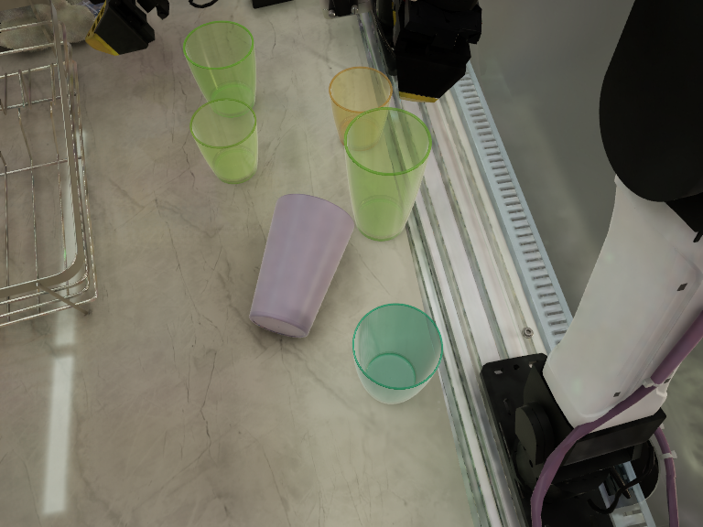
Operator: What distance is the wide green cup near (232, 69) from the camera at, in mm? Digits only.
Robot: 639
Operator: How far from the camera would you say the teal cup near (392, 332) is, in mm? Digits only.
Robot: 531
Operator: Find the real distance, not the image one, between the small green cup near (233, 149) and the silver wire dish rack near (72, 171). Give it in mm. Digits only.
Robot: 160
